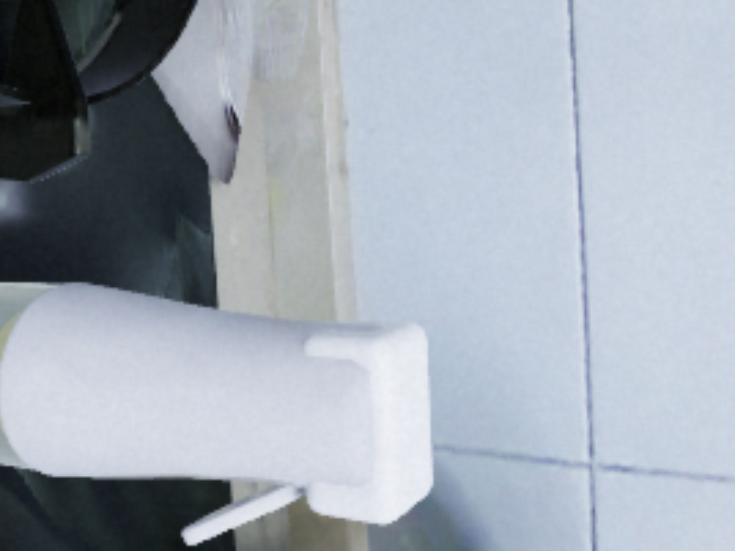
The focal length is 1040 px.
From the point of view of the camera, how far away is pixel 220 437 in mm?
230

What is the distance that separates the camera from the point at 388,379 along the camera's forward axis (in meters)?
0.219

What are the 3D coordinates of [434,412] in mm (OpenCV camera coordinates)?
(33, 71, 559)

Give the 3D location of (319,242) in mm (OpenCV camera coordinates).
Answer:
(-26, -18, 553)

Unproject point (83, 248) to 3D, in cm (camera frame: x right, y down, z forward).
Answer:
(-11.7, -1.1, 41.7)

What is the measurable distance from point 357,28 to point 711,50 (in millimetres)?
173

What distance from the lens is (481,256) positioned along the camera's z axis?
0.533 metres

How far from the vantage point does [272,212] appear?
562 millimetres

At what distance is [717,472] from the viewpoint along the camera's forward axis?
1.652ft

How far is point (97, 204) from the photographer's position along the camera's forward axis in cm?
42.4

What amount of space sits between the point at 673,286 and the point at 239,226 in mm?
211

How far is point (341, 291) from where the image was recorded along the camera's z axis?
55.7 centimetres

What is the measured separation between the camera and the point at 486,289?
53.5 centimetres

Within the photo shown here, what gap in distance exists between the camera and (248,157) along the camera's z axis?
542 millimetres
